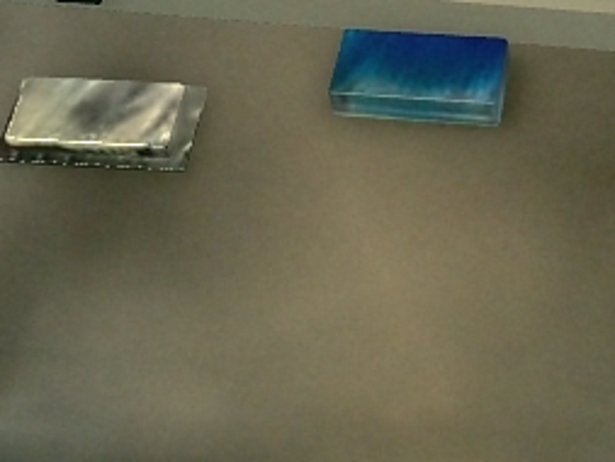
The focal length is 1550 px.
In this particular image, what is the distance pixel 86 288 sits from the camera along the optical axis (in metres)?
0.850

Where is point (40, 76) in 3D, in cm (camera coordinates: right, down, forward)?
(-16.0, -9.3, 94.0)

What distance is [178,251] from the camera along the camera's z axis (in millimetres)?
852

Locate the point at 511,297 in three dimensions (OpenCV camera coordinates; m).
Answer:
(0.106, 0.035, 0.798)

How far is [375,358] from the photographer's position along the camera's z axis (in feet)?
2.604

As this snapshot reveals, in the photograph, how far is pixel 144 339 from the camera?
82.6 centimetres

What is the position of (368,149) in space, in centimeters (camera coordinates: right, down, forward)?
(3.4, -4.6, 86.6)

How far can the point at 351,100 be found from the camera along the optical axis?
0.866m

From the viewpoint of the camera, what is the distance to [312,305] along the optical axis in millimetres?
818

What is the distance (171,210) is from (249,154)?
54mm

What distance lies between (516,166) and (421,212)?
5.9 cm

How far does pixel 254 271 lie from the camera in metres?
0.836

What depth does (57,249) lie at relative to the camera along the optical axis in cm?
86.8

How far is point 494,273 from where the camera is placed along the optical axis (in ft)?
2.650
